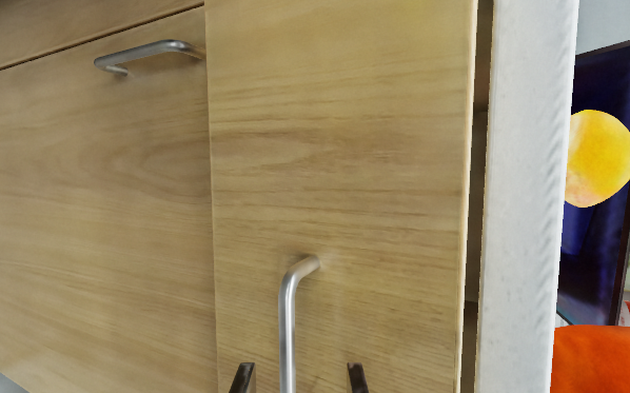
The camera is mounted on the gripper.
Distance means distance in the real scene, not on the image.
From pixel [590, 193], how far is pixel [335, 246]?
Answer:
About 13.9 centimeters.
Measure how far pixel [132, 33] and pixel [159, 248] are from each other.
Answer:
About 19.7 centimeters.
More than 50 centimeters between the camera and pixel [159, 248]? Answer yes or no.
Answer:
No.
